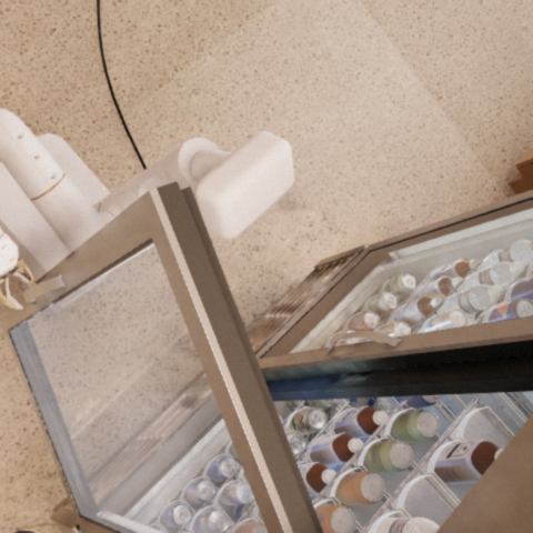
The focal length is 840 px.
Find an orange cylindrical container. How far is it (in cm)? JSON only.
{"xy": [369, 493], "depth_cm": 169.6}
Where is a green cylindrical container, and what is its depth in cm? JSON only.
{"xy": [419, 430], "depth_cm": 176.0}
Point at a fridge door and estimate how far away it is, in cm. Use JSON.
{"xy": [120, 341], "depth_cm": 149.5}
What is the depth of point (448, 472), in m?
1.565
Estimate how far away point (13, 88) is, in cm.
305.9
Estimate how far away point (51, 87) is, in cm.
311.0
